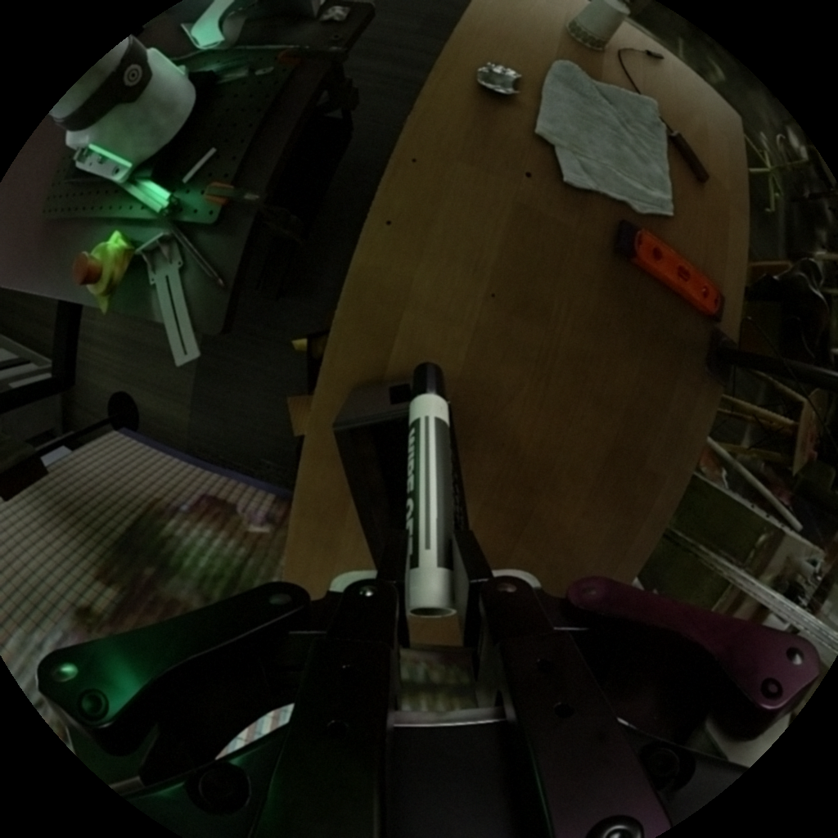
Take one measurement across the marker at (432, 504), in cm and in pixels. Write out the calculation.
Real span ≈ 1.7 cm
Edge pixels: (406, 506), (453, 504)
Apparent span = √((453 - 406)² + (506 - 504)²) = 47 px
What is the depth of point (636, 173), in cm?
28.6
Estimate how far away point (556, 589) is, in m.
0.455
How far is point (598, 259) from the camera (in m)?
0.324
